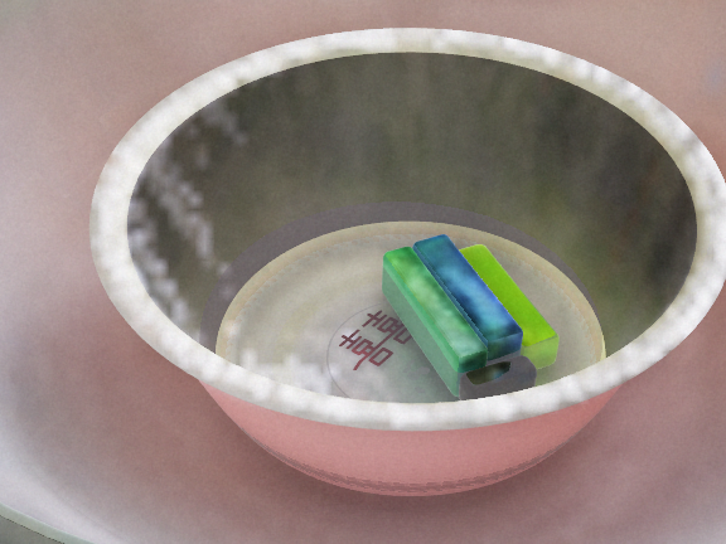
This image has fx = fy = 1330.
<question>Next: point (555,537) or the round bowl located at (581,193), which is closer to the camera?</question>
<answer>point (555,537)</answer>
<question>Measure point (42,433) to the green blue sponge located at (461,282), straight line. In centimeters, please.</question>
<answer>17.3 cm</answer>
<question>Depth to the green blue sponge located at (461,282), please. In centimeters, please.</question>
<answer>52.5 cm</answer>
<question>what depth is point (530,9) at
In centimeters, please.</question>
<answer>60.6 cm</answer>
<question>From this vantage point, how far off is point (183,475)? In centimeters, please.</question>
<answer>46.7 cm</answer>
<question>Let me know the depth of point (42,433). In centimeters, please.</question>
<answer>44.6 cm</answer>
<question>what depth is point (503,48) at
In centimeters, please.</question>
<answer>54.9 cm</answer>
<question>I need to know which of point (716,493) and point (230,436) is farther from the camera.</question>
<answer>point (230,436)</answer>
